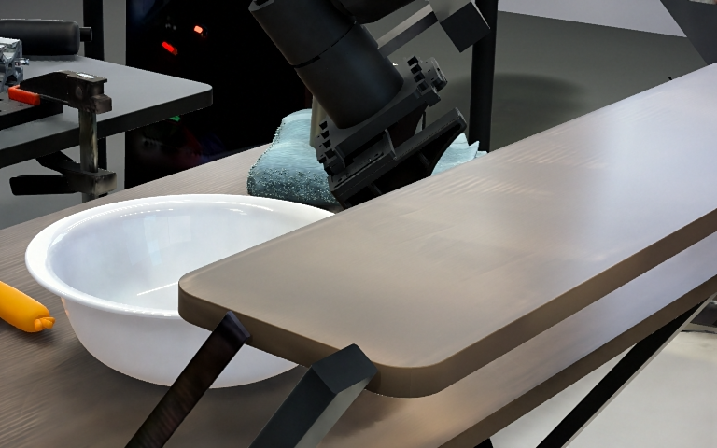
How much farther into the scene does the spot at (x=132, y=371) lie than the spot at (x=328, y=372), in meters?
0.258 m.
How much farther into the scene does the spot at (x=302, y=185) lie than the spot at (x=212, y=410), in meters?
0.339 m.
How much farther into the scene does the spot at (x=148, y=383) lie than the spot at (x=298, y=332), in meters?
0.248 m.
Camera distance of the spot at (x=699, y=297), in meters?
1.120 m.
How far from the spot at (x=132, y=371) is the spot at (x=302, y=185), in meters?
0.368 m.
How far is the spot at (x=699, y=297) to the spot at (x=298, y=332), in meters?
0.502 m.
